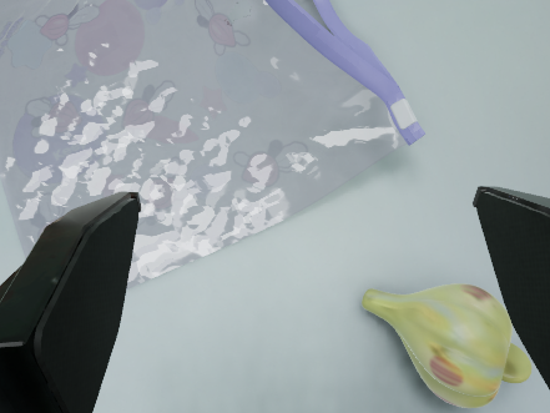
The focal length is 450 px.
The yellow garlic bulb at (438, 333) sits 8.6 inches from the camera.
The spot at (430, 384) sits 9.1 inches from the camera.
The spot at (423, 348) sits 8.8 inches from the camera.
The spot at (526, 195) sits 3.9 inches from the camera.
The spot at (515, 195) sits 3.9 inches from the camera.
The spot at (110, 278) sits 3.5 inches from the camera.
